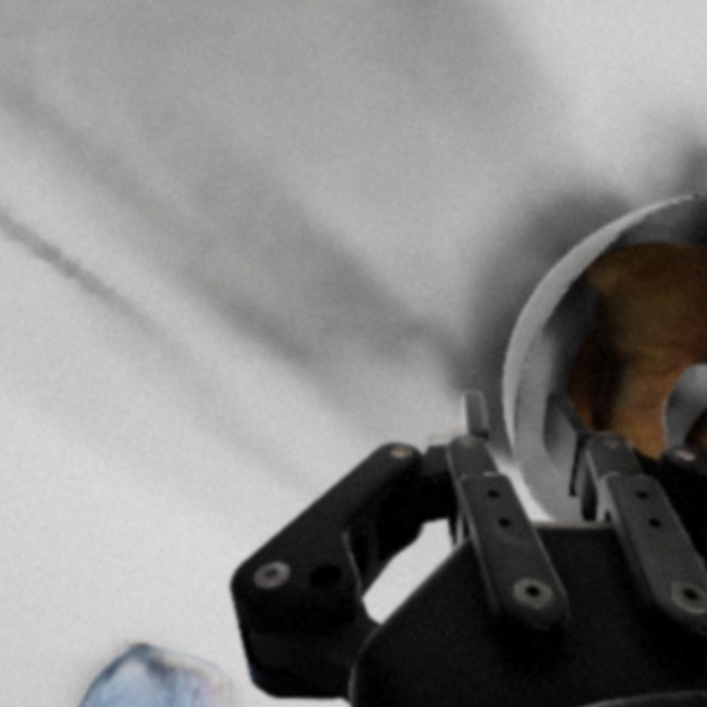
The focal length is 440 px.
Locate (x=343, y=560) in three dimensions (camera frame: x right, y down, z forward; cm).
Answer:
(-0.1, 4.1, 8.5)

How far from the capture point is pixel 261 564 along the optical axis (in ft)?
0.286

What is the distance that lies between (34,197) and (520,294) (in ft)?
0.701

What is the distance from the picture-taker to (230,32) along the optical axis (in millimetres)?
189

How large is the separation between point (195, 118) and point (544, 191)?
6.10 inches

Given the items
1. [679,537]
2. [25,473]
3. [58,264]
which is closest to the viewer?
[679,537]

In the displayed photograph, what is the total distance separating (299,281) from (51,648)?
0.836 ft

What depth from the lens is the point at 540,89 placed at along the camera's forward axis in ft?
0.631

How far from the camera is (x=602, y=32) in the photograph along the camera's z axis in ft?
0.608

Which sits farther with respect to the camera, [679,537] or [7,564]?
[7,564]

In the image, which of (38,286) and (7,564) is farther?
(7,564)

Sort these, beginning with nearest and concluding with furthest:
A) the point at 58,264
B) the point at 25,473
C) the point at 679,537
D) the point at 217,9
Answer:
1. the point at 679,537
2. the point at 217,9
3. the point at 58,264
4. the point at 25,473

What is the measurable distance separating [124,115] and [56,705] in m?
0.331

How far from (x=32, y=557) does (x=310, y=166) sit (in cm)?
24.4

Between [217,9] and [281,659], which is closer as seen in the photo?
[281,659]

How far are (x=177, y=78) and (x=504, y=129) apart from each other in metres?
0.135

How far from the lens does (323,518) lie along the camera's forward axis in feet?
0.321

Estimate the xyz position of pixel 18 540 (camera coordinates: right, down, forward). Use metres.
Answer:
(-0.163, 0.097, 0.255)

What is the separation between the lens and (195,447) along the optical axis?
24.2 centimetres

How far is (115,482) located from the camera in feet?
0.809

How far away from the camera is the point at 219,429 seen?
0.784ft

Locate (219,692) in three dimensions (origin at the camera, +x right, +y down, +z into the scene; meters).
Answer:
(-0.079, 0.215, 0.285)

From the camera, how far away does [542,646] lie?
0.061 m
